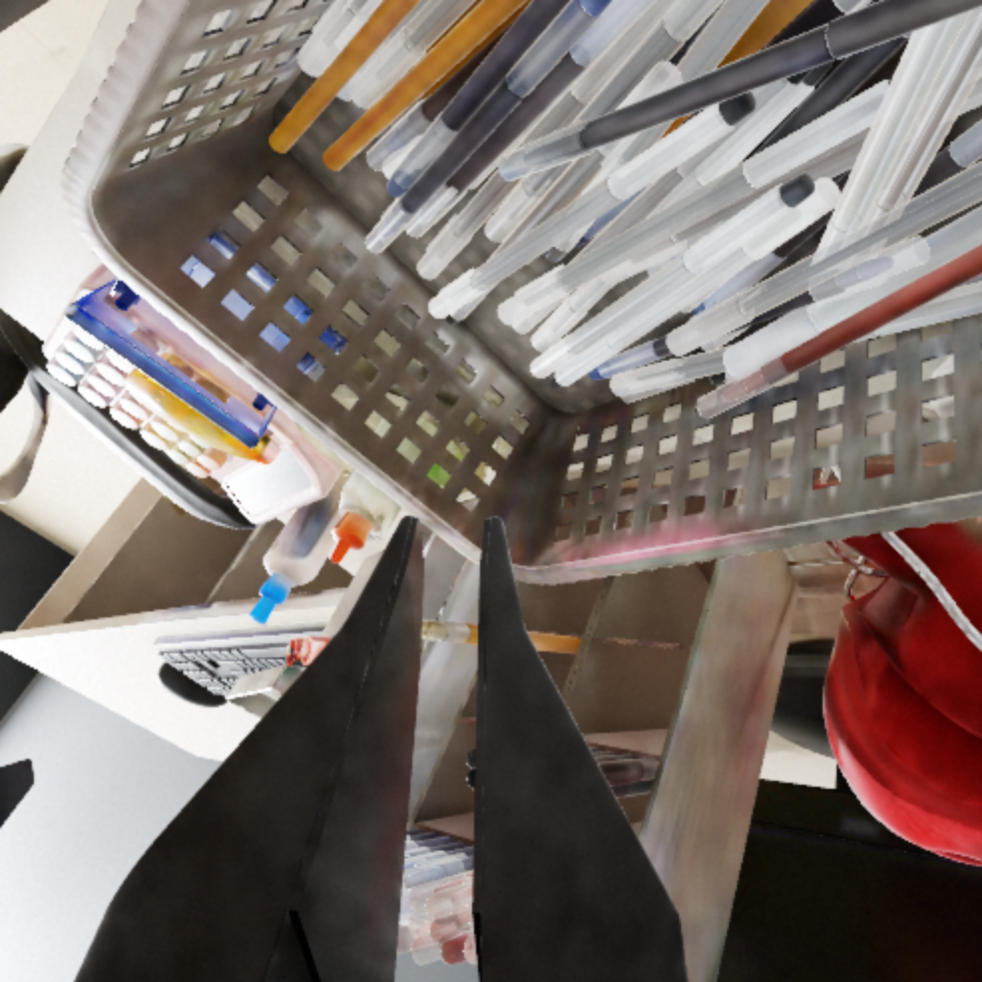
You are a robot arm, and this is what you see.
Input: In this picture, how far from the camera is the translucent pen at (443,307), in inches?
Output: That's 11.8 in.
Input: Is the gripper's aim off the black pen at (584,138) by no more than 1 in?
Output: No.
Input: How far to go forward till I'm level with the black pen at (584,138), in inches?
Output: Roughly 4.4 in.
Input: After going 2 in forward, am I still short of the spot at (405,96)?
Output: Yes.
